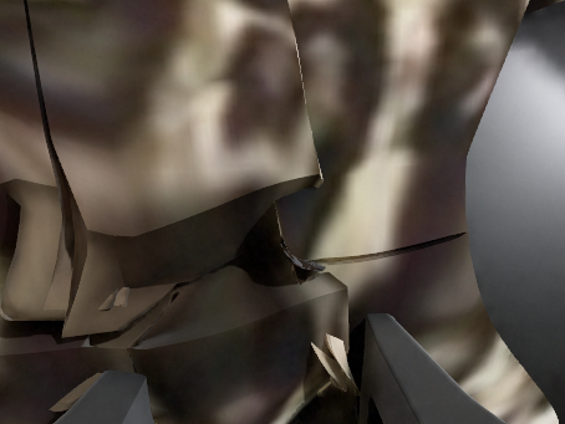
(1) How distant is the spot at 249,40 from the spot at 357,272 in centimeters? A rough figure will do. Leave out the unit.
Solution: 4
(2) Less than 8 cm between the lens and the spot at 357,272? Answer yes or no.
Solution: No.
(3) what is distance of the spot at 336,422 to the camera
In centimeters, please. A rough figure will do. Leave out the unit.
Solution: 10
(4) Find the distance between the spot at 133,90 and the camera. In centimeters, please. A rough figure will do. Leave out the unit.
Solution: 9
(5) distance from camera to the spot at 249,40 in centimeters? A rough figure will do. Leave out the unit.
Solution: 9
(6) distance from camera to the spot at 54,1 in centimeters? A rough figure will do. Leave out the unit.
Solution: 9
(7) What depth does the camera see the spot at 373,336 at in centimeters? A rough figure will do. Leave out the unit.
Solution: 10
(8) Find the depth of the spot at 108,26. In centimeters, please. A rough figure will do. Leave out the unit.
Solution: 9
